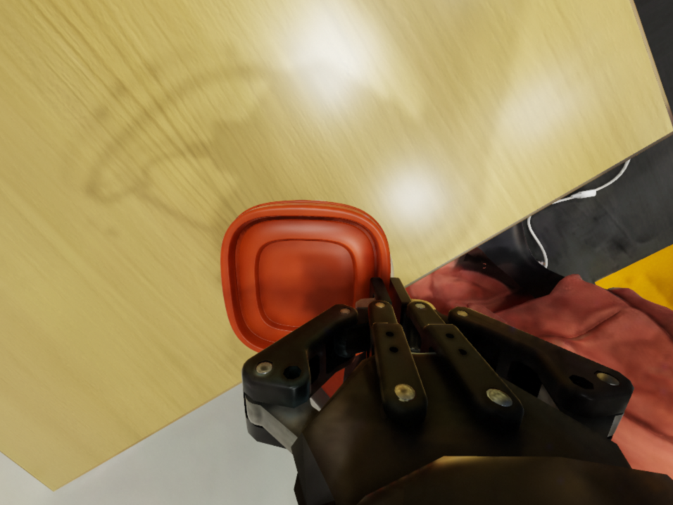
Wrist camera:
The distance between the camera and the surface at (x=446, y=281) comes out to 52.0 cm.
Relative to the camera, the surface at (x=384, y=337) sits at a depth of 9.4 cm.
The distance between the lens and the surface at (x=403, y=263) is 26.2 cm.
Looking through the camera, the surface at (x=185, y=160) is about 24.3 cm away.
